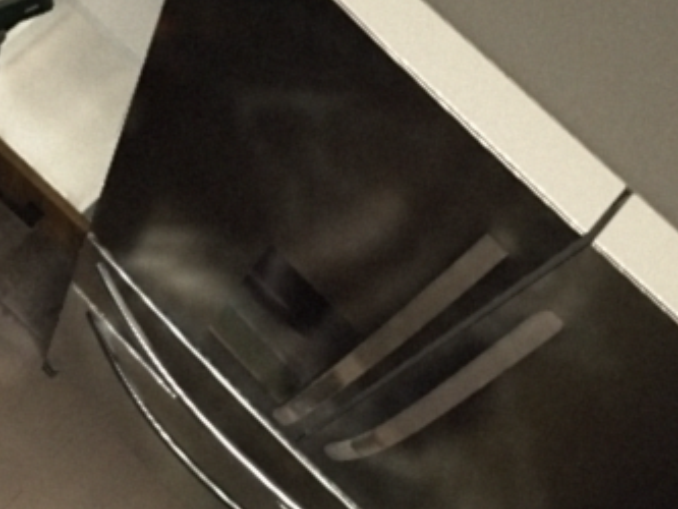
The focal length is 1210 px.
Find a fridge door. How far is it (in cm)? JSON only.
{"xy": [273, 115], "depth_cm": 123.6}
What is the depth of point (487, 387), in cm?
127.9
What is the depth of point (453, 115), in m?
1.019
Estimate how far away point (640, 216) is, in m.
1.013
